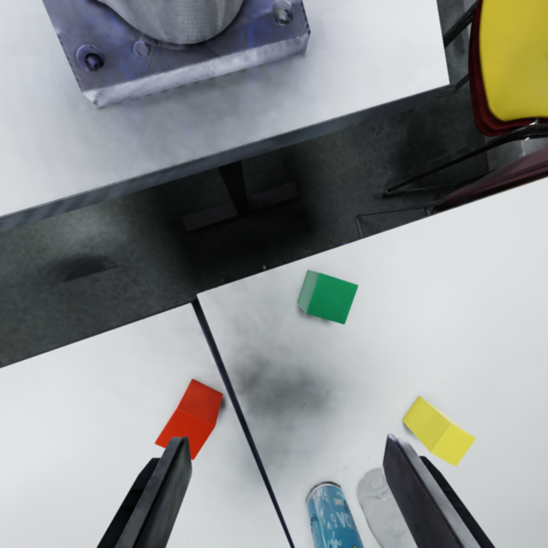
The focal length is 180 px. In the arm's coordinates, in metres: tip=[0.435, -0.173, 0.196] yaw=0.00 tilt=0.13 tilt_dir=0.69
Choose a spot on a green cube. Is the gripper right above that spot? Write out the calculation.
Green cube: at (316, 288)
Spot straight below the gripper: (267, 316)
Offset right in the image ≈ 0.054 m
Offset up in the image ≈ 0.047 m
Image right, in the arm's axes = (cos(yaw), sin(yaw)) = (cos(0.00), sin(0.00)) = (1.000, 0.000)
Image up, in the arm's axes = (-sin(yaw), cos(yaw)) = (0.000, 1.000)
Move = offset right × image right + offset up × image up = 0.054 × (1.000, 0.000) + 0.047 × (0.000, 1.000) = (0.054, 0.047) m
New position = tip + move = (0.435, -0.173) + (0.054, 0.047) = (0.489, -0.126) m
Length of the move = √(0.054² + 0.047²) = 0.072 m
Lined up (within 0.02 m)? 0.072 ≥ 0.02, so no
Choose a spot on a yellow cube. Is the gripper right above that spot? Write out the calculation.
Yellow cube: at (441, 434)
Spot straight below the gripper: (267, 316)
Offset right in the image ≈ 0.235 m
Offset up in the image ≈ -0.160 m
Image right, in the arm's axes = (cos(yaw), sin(yaw)) = (cos(0.00), sin(0.00)) = (1.000, 0.000)
Image up, in the arm's axes = (-sin(yaw), cos(yaw)) = (0.000, 1.000)
Move = offset right × image right + offset up × image up = 0.235 × (1.000, 0.000) + (-0.160) × (0.000, 1.000) = (0.235, -0.160) m
New position = tip + move = (0.435, -0.173) + (0.235, -0.160) = (0.670, -0.333) m
Length of the move = √(0.235² + (-0.160)²) = 0.284 m
Lined up (within 0.02 m)? 0.284 ≥ 0.02, so no
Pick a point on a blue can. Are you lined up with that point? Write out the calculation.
Blue can: at (322, 512)
Spot straight below the gripper: (267, 316)
Offset right in the image ≈ 0.076 m
Offset up in the image ≈ -0.281 m
Image right, in the arm's axes = (cos(yaw), sin(yaw)) = (cos(0.00), sin(0.00)) = (1.000, 0.000)
Image up, in the arm's axes = (-sin(yaw), cos(yaw)) = (0.000, 1.000)
Move = offset right × image right + offset up × image up = 0.076 × (1.000, 0.000) + (-0.281) × (0.000, 1.000) = (0.076, -0.281) m
New position = tip + move = (0.435, -0.173) + (0.076, -0.281) = (0.511, -0.454) m
Length of the move = √(0.076² + (-0.281)²) = 0.291 m
Lined up (within 0.02 m)? 0.291 ≥ 0.02, so no
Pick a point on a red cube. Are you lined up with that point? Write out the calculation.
Red cube: at (202, 402)
Spot straight below the gripper: (267, 316)
Offset right in the image ≈ -0.084 m
Offset up in the image ≈ -0.099 m
Image right, in the arm's axes = (cos(yaw), sin(yaw)) = (cos(0.00), sin(0.00)) = (1.000, 0.000)
Image up, in the arm's axes = (-sin(yaw), cos(yaw)) = (0.000, 1.000)
Move = offset right × image right + offset up × image up = -0.084 × (1.000, 0.000) + (-0.099) × (0.000, 1.000) = (-0.084, -0.099) m
New position = tip + move = (0.435, -0.173) + (-0.084, -0.099) = (0.351, -0.272) m
Length of the move = √((-0.084)² + (-0.099)²) = 0.130 m
Lined up (within 0.02 m)? 0.130 ≥ 0.02, so no
